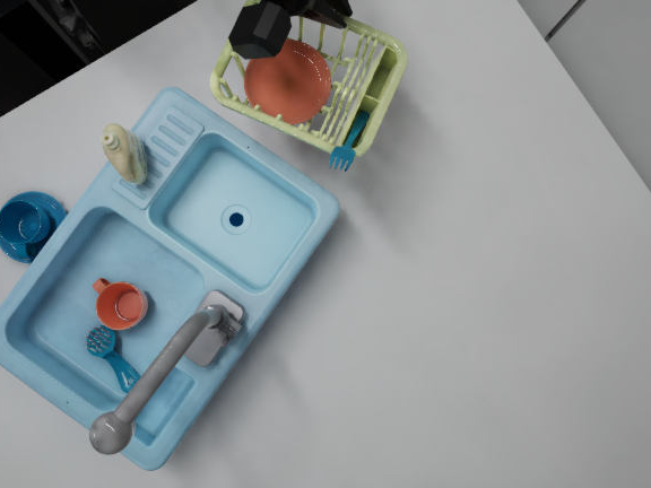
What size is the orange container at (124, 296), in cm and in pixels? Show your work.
Real size ≈ 6.3 cm
Opposite edges: (96, 303), (147, 303)
Apparent size = 147 - 96 = 51 px
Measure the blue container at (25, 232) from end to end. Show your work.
Real size ≈ 6.2 cm
Opposite edges: (5, 204), (37, 241)
Apparent size = √((37 - 5)² + (241 - 204)²) = 49 px
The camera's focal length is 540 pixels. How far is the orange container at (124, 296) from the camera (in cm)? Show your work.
Depth = focal length · real size / apparent size = 540 · 6.3 / 51 = 66.7 cm
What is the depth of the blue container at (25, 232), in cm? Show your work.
Depth = focal length · real size / apparent size = 540 · 6.2 / 49 = 68.3 cm
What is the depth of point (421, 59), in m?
0.763
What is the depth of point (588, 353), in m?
0.723
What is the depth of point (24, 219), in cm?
73.6
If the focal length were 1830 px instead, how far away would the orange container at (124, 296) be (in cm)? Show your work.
Depth = focal length · real size / apparent size = 1830 · 6.3 / 51 = 226.1 cm
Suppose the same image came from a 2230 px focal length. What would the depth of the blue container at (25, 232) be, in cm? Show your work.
Depth = focal length · real size / apparent size = 2230 · 6.2 / 49 = 282.2 cm
